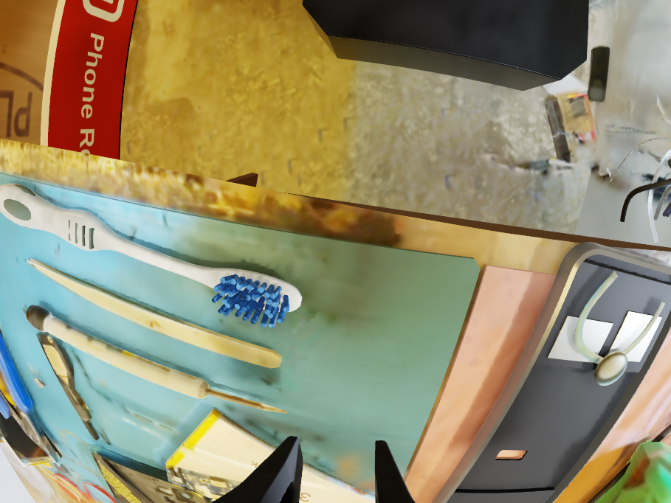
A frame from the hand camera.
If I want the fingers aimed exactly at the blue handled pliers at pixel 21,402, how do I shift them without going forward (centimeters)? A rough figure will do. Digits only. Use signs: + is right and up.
-20, -5
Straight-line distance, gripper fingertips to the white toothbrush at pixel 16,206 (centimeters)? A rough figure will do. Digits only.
16
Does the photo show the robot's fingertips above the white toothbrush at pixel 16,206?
no
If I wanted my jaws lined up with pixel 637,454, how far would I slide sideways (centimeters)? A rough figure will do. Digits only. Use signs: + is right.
16
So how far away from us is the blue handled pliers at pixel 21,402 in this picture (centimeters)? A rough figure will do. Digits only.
12
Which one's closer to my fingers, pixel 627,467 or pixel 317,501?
pixel 317,501
